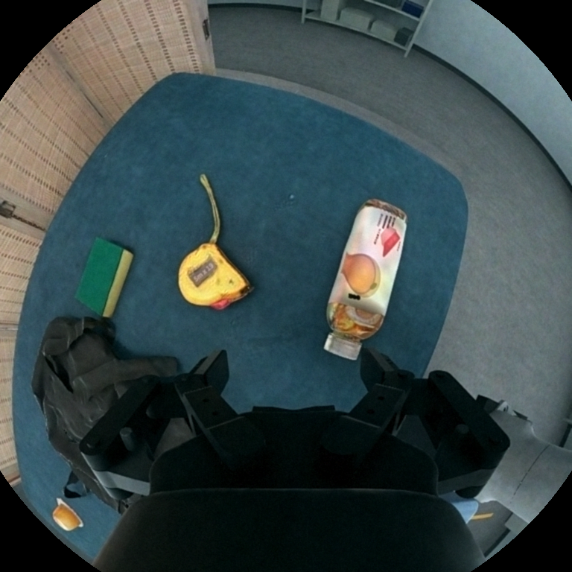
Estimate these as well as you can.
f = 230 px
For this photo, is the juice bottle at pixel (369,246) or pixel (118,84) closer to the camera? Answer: The juice bottle at pixel (369,246)
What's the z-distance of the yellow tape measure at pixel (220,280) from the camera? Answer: 25.0 centimetres
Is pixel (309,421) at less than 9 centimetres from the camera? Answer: Yes
